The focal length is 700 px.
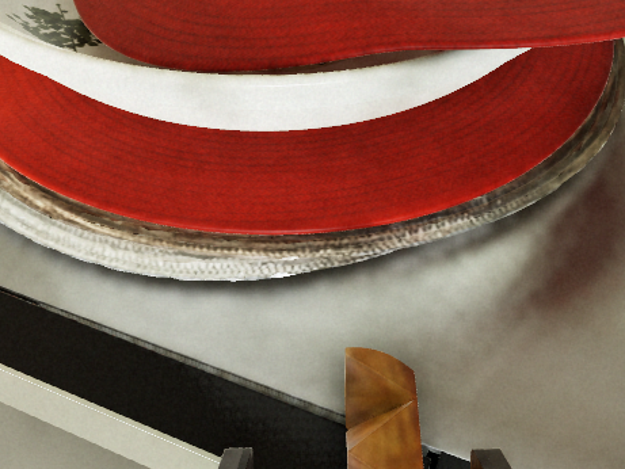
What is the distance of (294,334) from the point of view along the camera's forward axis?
0.899ft

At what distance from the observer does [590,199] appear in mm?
321

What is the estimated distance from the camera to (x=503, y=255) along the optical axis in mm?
299

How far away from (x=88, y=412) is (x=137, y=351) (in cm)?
2.9

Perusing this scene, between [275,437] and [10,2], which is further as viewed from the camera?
[10,2]

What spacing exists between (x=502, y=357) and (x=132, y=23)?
21.3 cm

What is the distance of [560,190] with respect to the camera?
12.82 inches

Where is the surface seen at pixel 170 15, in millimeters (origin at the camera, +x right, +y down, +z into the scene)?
(-61, -94, 306)

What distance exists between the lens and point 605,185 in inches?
12.89

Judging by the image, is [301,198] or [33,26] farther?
[33,26]

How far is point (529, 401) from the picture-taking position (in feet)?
0.821

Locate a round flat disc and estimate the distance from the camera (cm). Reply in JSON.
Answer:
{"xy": [194, 269], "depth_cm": 29.0}

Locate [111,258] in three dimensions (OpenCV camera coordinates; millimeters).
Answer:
(-84, 10, 295)

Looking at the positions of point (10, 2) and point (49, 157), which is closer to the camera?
point (49, 157)

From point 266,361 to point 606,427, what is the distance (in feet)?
0.413

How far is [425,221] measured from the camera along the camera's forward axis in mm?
301

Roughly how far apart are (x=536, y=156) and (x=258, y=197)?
12.7 centimetres

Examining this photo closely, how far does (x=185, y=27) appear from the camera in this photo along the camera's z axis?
0.297 meters
